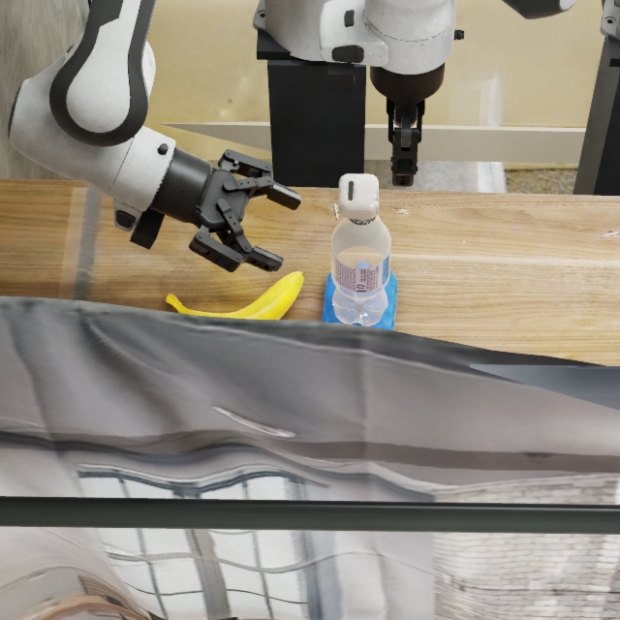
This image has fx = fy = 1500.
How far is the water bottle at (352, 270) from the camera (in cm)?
175.9
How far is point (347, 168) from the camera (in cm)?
230.6
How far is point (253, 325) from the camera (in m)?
0.86
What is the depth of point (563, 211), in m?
1.98
